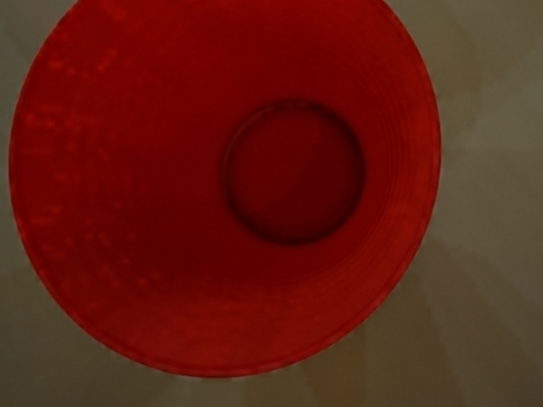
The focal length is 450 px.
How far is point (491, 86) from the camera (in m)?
0.161
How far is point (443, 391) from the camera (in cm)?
15.0
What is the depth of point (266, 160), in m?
0.162
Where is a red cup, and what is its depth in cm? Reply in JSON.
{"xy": [236, 149], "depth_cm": 16.4}
